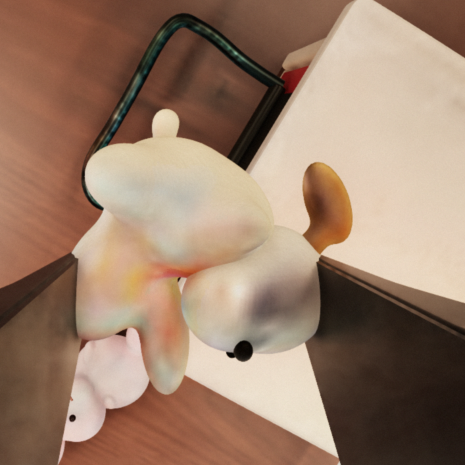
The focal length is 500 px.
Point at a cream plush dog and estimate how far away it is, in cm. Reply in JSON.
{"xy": [252, 309], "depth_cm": 9.7}
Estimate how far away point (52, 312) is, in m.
0.09
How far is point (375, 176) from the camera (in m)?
0.18
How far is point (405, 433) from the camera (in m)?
0.07
